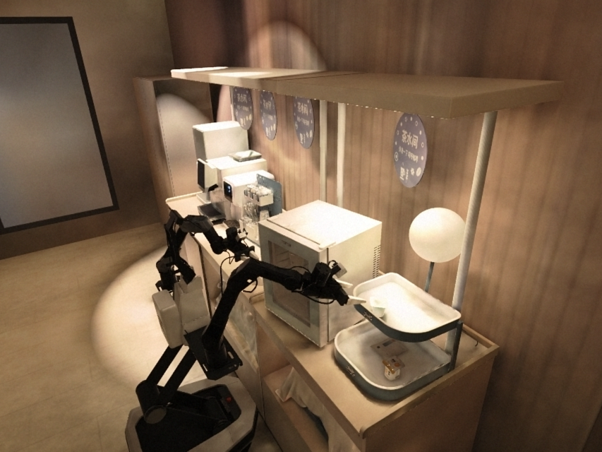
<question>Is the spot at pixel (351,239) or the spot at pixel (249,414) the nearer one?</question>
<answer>the spot at pixel (351,239)</answer>
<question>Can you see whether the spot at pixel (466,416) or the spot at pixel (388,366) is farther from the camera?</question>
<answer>the spot at pixel (466,416)</answer>
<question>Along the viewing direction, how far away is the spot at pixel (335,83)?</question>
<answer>133 cm</answer>
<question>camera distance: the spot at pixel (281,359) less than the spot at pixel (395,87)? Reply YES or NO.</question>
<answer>NO</answer>
